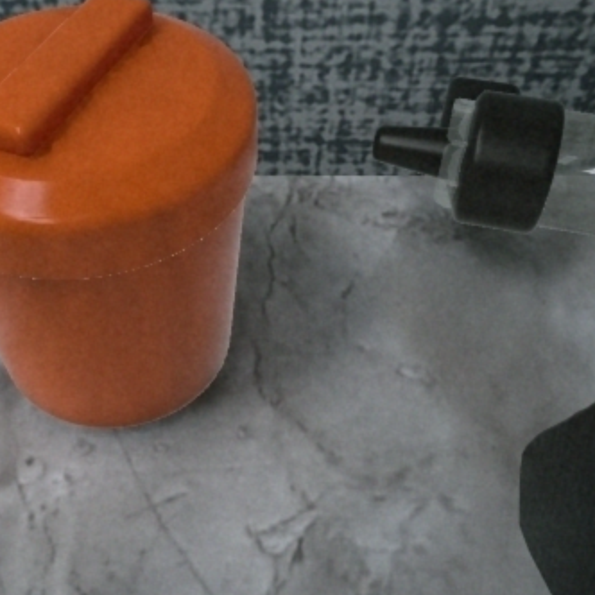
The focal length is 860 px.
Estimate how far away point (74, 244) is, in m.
0.135
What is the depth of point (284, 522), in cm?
17.4
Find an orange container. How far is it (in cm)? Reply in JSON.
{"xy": [85, 258], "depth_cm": 13.8}
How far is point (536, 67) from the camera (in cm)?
25.6
